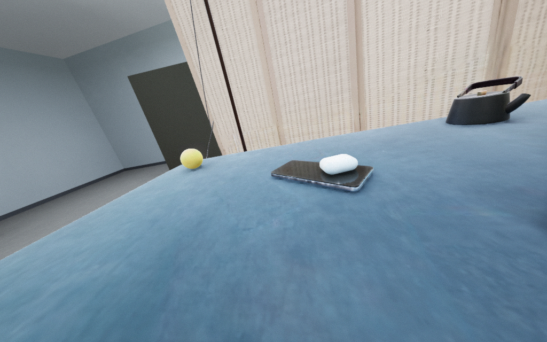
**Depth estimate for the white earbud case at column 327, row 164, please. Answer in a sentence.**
The distance from the camera to the white earbud case at column 327, row 164 is 260 mm.

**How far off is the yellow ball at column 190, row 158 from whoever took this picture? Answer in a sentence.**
The yellow ball at column 190, row 158 lies at roughly 493 mm from the camera.

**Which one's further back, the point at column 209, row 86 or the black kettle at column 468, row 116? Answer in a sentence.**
Comparing how far the point at column 209, row 86 and the black kettle at column 468, row 116 are from the camera, the farther is the point at column 209, row 86.

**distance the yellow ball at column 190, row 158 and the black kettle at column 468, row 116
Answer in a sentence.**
A string stretched from the yellow ball at column 190, row 158 to the black kettle at column 468, row 116 would measure 687 mm.

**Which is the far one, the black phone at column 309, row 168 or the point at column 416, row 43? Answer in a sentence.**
Between the black phone at column 309, row 168 and the point at column 416, row 43, the greater distance from the camera belongs to the point at column 416, row 43.

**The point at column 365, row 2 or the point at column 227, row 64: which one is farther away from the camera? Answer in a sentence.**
Looking at the point at column 365, row 2 and the point at column 227, row 64, the one further back is the point at column 227, row 64.

